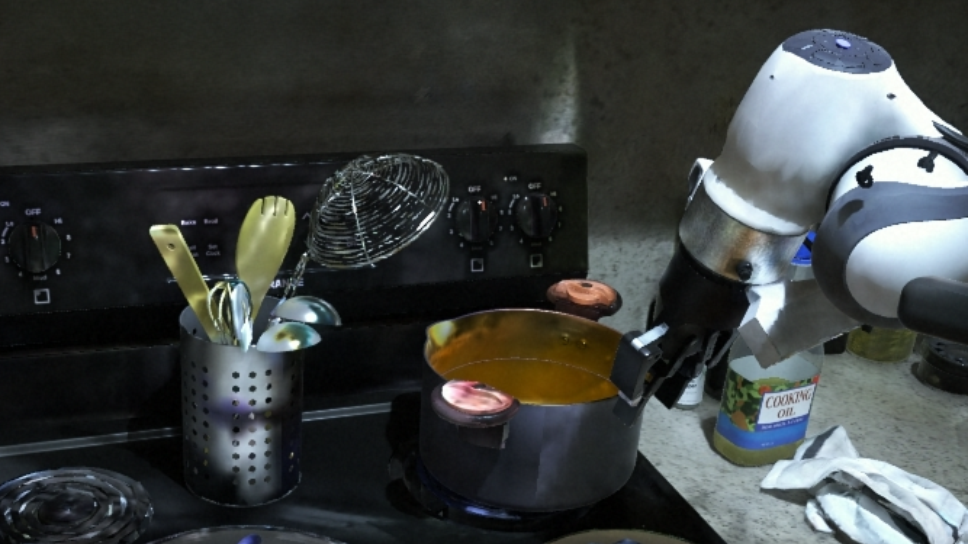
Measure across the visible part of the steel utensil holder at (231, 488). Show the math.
Real size ~ 11.9 cm
Edge pixels: (181, 403), (303, 400)
Size in pixels = sqrt((303 - 181)**2 + (403 - 400)**2) = 122 px
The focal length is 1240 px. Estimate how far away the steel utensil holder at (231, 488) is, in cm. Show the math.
Depth = focal length * real size / size in pixels = 1240 * 11.9 / 122 = 121.0 cm
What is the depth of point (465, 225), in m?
1.375
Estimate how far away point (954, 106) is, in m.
1.681
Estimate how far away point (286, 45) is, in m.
1.349
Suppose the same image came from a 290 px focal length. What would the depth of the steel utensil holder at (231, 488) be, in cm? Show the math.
Depth = focal length * real size / size in pixels = 290 * 11.9 / 122 = 28.3 cm
